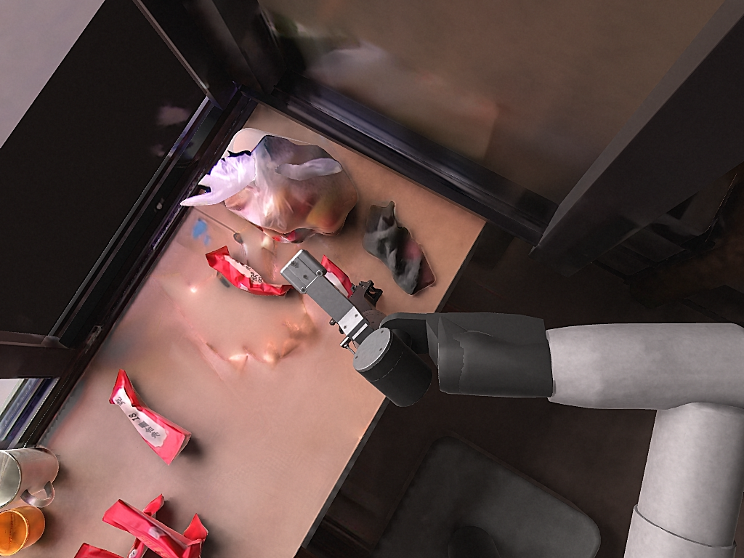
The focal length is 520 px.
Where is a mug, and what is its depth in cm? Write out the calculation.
Pixel: (14, 471)
Opposite edges: (29, 448), (29, 504)
Apparent size = 504 − 448 = 56 px
Actual size ≈ 9.0 cm
Distance from the camera = focal length × actual size / apparent size = 520 × 9.0 / 56 = 83.6 cm
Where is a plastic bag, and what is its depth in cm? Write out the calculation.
Pixel: (306, 185)
Opposite edges: (216, 163), (348, 212)
Apparent size = √((348 − 216)² + (212 − 163)²) = 141 px
Actual size ≈ 22.8 cm
Distance from the camera = focal length × actual size / apparent size = 520 × 22.8 / 141 = 84.1 cm
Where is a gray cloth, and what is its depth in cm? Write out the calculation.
Pixel: (383, 229)
Opposite edges: (369, 209), (417, 291)
Apparent size = √((417 − 369)² + (291 − 209)²) = 95 px
Actual size ≈ 16.6 cm
Distance from the camera = focal length × actual size / apparent size = 520 × 16.6 / 95 = 90.9 cm
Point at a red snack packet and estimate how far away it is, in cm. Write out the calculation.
Pixel: (253, 282)
Opposite edges: (208, 252), (281, 296)
Apparent size = √((281 − 208)² + (296 − 252)²) = 85 px
Actual size ≈ 14.4 cm
Distance from the camera = focal length × actual size / apparent size = 520 × 14.4 / 85 = 88.1 cm
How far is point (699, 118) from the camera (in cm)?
37.5
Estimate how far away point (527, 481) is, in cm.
144.9
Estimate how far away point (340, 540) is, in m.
1.695
